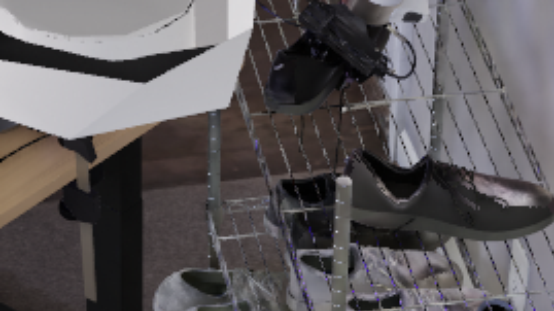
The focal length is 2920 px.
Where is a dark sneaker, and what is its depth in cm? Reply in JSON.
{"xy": [464, 215], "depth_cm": 418.4}
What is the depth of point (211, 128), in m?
4.804
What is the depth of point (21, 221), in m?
5.088
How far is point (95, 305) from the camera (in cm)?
456.9
